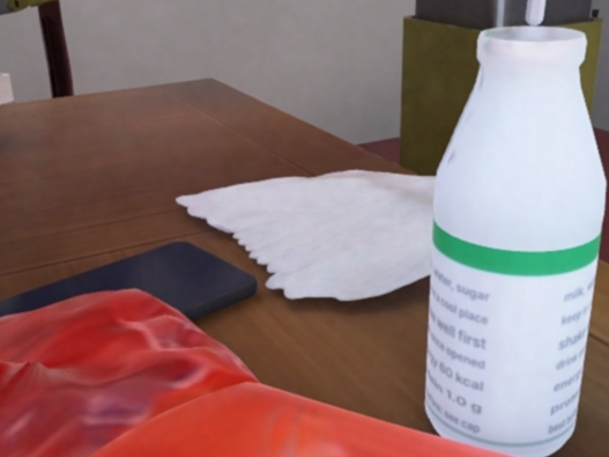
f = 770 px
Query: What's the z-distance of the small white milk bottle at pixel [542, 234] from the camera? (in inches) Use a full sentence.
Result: The range from the camera to the small white milk bottle at pixel [542, 234] is 8.8 in.
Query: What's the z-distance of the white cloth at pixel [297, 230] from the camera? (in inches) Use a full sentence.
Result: The range from the camera to the white cloth at pixel [297, 230] is 16.7 in.
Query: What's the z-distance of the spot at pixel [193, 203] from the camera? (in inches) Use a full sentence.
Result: The range from the camera to the spot at pixel [193, 203] is 18.4 in.
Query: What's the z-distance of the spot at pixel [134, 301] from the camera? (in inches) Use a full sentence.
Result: The range from the camera to the spot at pixel [134, 301] is 12.2 in.
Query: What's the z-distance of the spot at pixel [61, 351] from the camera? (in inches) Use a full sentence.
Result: The range from the camera to the spot at pixel [61, 351] is 10.4 in.
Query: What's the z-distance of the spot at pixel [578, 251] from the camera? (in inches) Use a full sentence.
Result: The range from the camera to the spot at pixel [578, 251] is 9.0 in.
